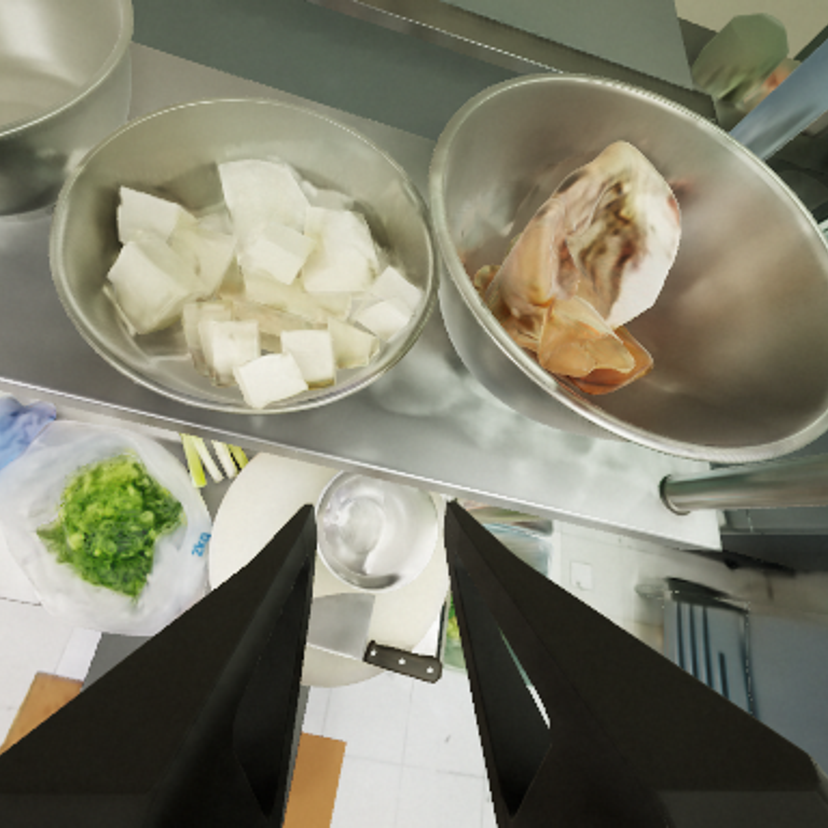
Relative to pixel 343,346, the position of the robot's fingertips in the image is lower.
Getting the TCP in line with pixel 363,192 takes 0.3 inches to the left and 3.7 inches up.
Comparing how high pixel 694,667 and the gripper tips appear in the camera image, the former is lower.
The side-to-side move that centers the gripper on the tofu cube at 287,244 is 1.7 inches to the left.
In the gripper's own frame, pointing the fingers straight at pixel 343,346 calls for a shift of 0.6 inches to the left and 1.0 inches up.
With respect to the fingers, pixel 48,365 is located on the left.
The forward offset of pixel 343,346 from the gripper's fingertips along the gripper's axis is 3.4 inches.
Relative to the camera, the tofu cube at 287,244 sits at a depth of 6.8 inches.
